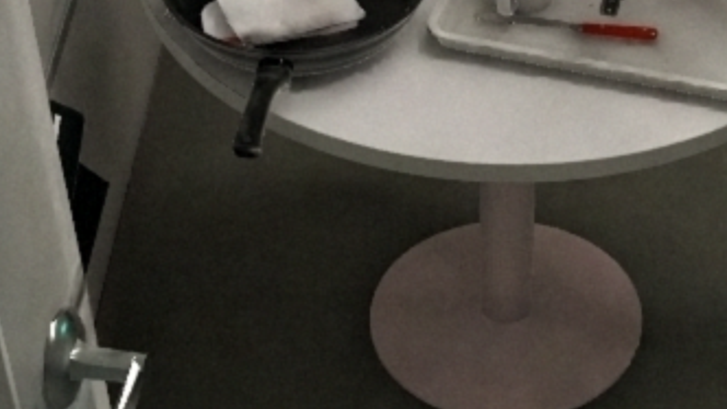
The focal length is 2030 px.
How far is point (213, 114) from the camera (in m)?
3.30
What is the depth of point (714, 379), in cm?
293.7
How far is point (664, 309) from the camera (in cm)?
303.3
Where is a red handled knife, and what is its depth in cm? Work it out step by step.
Location: (585, 27)
Edges: (475, 18), (658, 34)
Span in pixels = √((658 - 475)² + (34 - 18)²) = 184 px
Real span ≈ 21.1 cm
Depth = focal length · real span / span in pixels = 2030 · 21.1 / 184 = 232.8 cm
